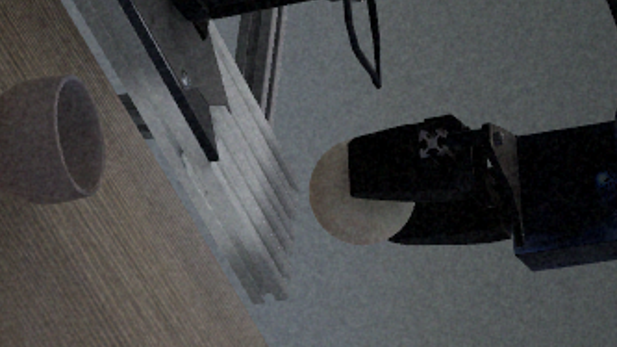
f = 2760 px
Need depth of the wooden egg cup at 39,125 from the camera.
1043 mm
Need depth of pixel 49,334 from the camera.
1152 mm
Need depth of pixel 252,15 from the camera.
1556 mm
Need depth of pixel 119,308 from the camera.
1229 mm
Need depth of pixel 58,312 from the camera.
1164 mm
